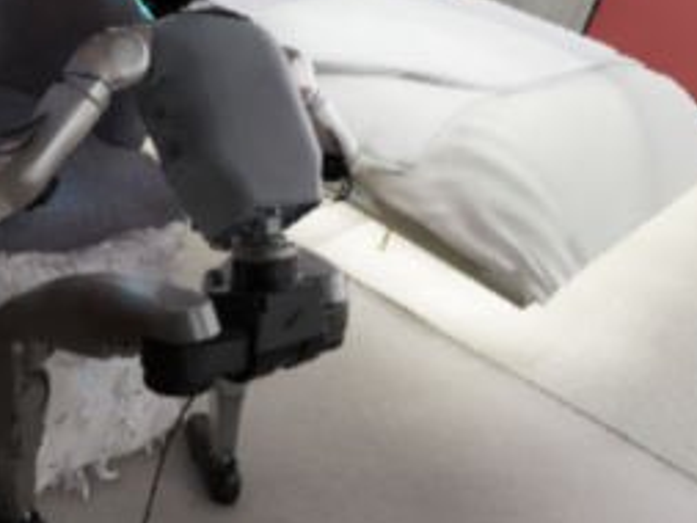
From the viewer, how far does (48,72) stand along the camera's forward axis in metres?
1.666

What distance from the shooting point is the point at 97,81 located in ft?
3.059

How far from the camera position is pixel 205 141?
0.943 metres

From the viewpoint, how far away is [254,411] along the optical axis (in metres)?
1.701

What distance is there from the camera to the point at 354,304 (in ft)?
7.051

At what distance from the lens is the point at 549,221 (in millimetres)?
2203

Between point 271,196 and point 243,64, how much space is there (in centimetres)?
18.6

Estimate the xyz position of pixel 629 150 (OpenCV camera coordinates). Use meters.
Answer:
(0.926, -0.382, 2.724)

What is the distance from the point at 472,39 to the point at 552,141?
2.137 ft

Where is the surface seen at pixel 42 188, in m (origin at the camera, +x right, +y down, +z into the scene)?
(-0.355, -0.086, 0.911)

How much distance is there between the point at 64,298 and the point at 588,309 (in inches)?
71.87

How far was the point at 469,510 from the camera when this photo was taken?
165.4 centimetres

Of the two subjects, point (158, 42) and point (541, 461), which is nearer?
point (158, 42)

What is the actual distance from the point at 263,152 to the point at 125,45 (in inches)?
8.39

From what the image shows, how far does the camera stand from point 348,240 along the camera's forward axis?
95.09 inches

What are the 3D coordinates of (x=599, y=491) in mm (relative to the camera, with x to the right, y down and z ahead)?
(521, 472, 1818)

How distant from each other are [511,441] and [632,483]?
27.1cm

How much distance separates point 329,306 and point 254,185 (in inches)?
8.83

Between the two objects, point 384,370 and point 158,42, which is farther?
point 384,370

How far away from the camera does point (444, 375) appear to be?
2.002 metres
